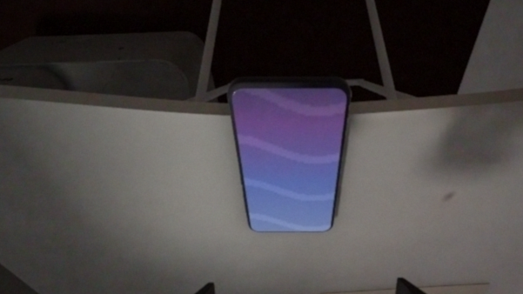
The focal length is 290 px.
To pick up the phone located at (x=275, y=151), how wide is it across? Use a full sentence.
Answer:
The width of the phone located at (x=275, y=151) is 2.7 inches.
Tell me how far into the scene the phone located at (x=275, y=151) sits, measured from the camera. Use a full sentence.
Answer:
Along the camera's viewing axis, the phone located at (x=275, y=151) is 7.4 inches out.
